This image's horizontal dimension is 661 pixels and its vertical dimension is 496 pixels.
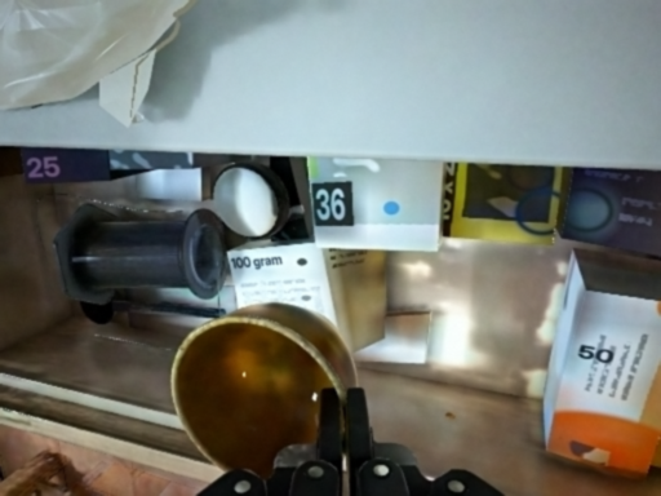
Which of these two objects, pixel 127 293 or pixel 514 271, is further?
pixel 127 293

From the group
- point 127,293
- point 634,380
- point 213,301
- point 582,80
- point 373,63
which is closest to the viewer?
point 582,80

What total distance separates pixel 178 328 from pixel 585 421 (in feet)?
1.307

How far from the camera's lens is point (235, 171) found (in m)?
0.388

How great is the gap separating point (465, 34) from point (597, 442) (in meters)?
0.295

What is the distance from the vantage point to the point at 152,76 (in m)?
0.229

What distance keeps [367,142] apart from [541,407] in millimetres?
319

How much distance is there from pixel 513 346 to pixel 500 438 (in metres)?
0.080

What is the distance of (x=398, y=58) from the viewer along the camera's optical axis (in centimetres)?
19.1

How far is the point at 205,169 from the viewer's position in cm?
45.8

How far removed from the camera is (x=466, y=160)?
0.194m

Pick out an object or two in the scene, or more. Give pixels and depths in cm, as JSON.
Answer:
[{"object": "short cylinder", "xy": [261, 207], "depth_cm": 38.6}]

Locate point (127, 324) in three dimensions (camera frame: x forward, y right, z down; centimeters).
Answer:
(55.8, -23.6, 8.9)

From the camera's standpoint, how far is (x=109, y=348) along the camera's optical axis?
19.99 inches

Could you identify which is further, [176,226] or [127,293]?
[127,293]

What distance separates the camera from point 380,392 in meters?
0.431

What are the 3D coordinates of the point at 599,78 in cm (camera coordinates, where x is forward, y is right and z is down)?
(17.0, 9.5, -6.0)

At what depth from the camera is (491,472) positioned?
33.8 centimetres
